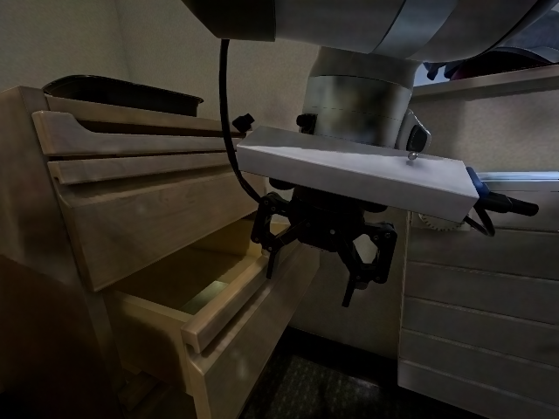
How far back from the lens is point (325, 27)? 104 millimetres
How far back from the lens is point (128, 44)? 777 millimetres
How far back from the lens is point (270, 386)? 671 millimetres
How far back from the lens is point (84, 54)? 696 millimetres
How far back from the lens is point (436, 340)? 431 millimetres
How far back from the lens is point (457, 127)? 443 millimetres
